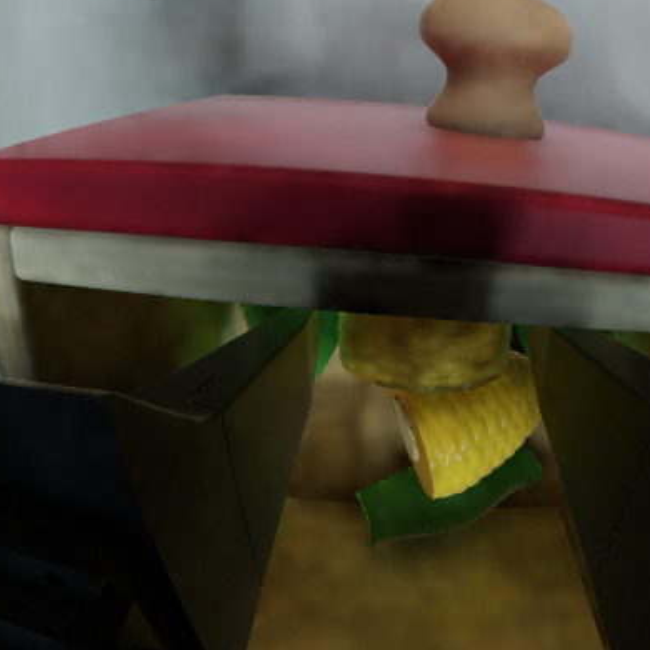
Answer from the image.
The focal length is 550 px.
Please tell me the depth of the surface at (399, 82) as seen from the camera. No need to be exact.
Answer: 11 cm.
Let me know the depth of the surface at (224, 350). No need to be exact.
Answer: About 9 cm from the camera.
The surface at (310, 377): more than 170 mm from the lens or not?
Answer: no
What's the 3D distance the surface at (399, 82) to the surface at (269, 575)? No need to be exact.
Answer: About 13 cm apart.
